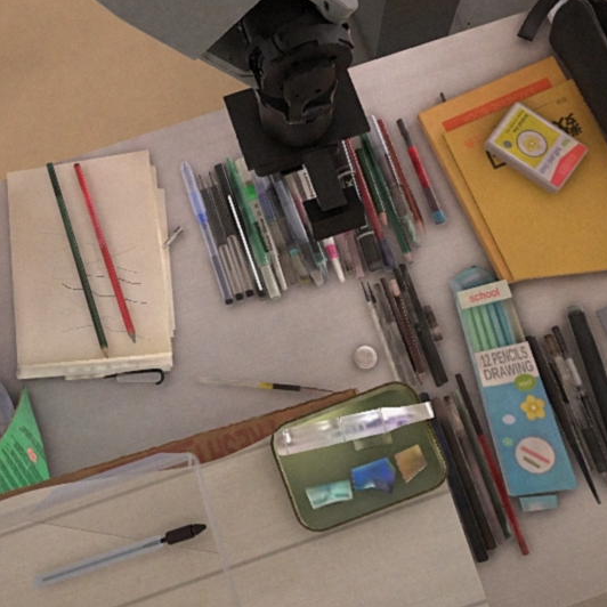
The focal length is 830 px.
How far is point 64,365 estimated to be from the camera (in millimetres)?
711

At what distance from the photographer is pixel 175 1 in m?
0.47

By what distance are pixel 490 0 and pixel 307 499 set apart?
103.6 centimetres

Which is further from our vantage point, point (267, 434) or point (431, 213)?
point (431, 213)

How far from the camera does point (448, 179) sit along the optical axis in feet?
2.45

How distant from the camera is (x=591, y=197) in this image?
729 mm

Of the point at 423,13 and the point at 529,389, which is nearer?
the point at 529,389

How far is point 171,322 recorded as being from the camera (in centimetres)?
72.2

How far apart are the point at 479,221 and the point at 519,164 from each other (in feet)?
0.20

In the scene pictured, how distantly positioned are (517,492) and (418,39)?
781 mm

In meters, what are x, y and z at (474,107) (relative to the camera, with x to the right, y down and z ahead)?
(0.155, -0.178, 0.750)

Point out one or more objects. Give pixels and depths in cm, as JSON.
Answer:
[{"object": "clear plastic tray", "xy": [184, 498], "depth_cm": 53.5}, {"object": "small yellow box", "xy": [537, 151], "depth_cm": 72.5}, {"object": "blue pencil pack", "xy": [529, 466], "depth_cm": 68.4}, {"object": "green pen", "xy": [243, 203], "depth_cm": 73.8}, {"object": "green writing utensil", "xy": [405, 249], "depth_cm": 73.0}, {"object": "clear cylinder", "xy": [288, 444], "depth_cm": 50.8}]

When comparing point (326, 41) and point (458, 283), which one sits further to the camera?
point (458, 283)

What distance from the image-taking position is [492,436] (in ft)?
2.31

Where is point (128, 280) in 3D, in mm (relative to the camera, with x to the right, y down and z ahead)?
(-155, -21, 728)

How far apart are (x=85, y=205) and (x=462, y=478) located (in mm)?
406

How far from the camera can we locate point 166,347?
0.72 m

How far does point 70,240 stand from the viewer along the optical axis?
2.398 ft
